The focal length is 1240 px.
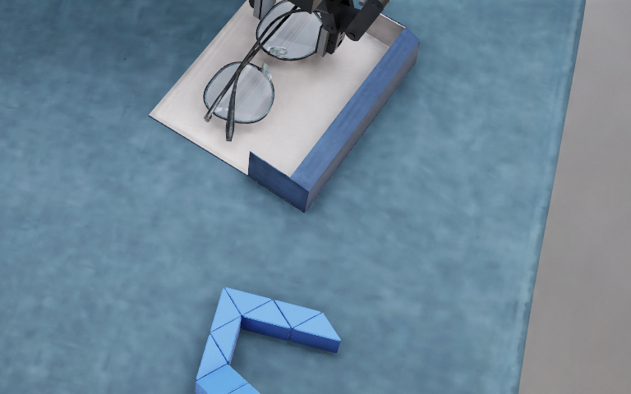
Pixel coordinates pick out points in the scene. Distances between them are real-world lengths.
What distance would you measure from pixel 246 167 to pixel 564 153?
996 mm

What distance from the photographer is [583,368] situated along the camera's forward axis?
164.3cm

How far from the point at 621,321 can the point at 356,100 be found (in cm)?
91.6

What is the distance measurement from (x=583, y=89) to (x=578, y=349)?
41.6 cm

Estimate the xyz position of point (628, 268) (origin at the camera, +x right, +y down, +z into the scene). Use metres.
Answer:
(0.434, 0.099, 1.718)

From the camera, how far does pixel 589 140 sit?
1.808m

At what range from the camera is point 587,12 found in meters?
1.915

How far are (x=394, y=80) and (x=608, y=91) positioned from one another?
1.021m

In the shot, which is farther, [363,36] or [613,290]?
[613,290]

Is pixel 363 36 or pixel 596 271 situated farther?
pixel 596 271

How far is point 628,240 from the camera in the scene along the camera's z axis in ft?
5.702

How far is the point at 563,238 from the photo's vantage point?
1.730 meters

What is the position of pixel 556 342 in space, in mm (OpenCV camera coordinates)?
(323, 195, 1656)

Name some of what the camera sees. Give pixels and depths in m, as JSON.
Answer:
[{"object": "blue snake puzzle", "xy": [310, 332], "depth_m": 0.809}, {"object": "wire rimmed glasses", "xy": [283, 36], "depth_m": 0.927}]

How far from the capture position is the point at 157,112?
0.900 meters

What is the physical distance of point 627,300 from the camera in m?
1.695

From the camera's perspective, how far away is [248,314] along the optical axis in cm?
81.1
